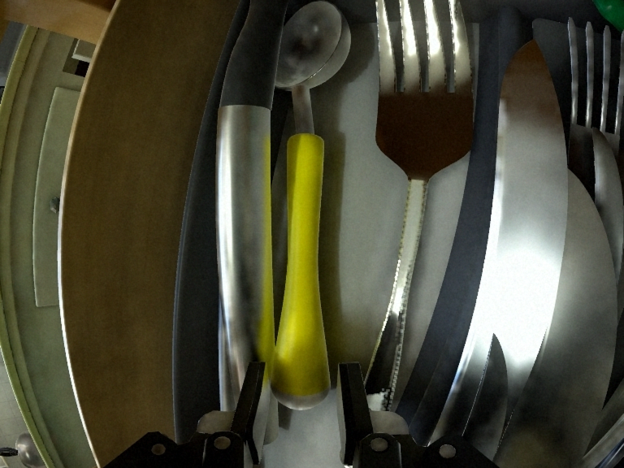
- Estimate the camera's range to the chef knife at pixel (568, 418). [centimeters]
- Roughly 5 cm from the viewpoint.
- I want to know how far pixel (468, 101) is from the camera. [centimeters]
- I'd say 9 cm.
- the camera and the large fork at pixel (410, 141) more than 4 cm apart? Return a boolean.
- true
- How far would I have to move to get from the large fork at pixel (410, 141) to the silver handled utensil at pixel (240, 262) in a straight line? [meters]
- Approximately 0.08 m.
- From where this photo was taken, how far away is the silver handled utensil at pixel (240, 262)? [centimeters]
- It's roughly 10 cm from the lens.
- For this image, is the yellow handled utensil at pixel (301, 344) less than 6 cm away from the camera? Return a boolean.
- false
